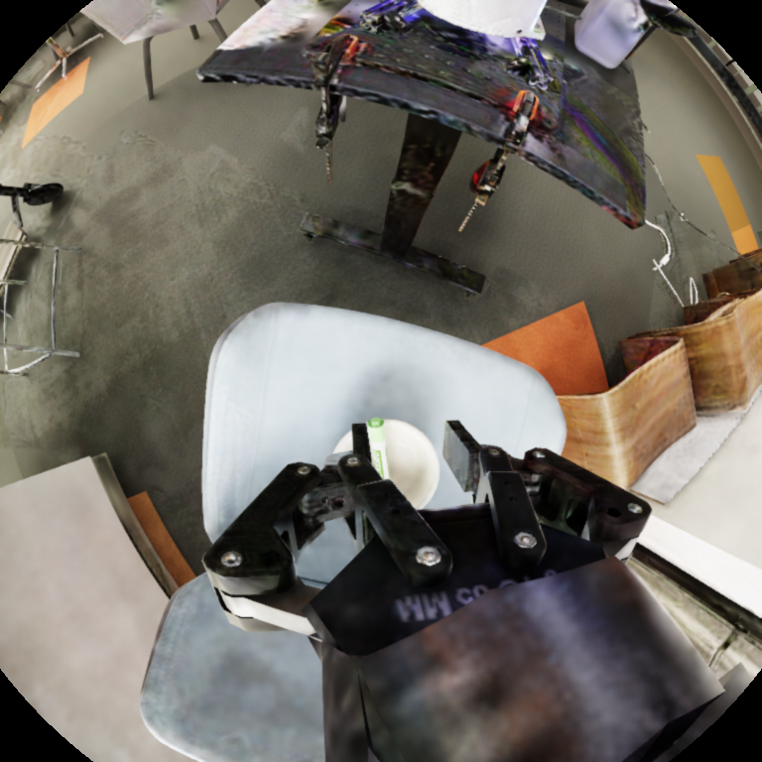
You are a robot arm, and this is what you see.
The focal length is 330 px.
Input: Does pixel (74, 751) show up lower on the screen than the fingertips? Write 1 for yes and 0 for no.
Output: 1
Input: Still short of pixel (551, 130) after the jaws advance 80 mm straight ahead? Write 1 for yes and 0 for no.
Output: 1
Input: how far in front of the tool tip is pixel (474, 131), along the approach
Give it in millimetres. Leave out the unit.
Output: 161
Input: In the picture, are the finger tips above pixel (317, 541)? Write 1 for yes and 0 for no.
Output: 1
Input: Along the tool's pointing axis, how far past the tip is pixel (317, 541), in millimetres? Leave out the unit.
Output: 208
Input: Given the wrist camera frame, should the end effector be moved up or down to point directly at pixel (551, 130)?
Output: up
